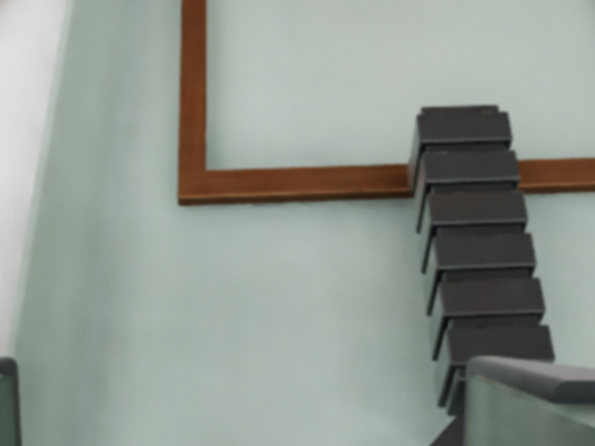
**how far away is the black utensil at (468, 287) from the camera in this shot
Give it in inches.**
It's about 5.7 inches away.

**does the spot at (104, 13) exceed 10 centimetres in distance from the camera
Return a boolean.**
True

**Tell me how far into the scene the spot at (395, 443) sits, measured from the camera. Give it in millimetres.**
The camera is 167 millimetres from the spot at (395, 443).

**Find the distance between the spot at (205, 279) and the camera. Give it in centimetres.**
18.4 centimetres, roughly.

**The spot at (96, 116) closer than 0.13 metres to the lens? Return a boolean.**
False

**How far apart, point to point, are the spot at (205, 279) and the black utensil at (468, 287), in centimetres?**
Estimated: 5.5 centimetres.

